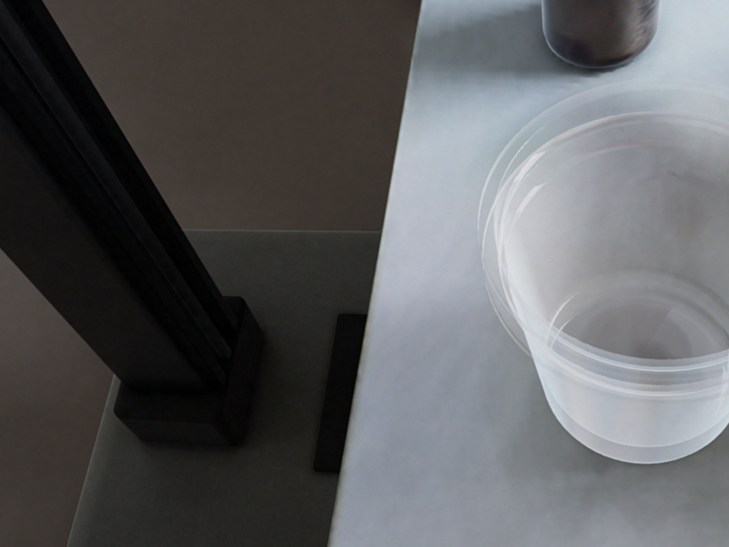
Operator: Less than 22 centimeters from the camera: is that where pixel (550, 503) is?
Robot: No.
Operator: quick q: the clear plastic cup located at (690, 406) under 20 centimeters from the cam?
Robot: No.
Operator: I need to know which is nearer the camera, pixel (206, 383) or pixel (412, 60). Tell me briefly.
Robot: Of pixel (206, 383) and pixel (412, 60), the shallower in depth is pixel (412, 60).
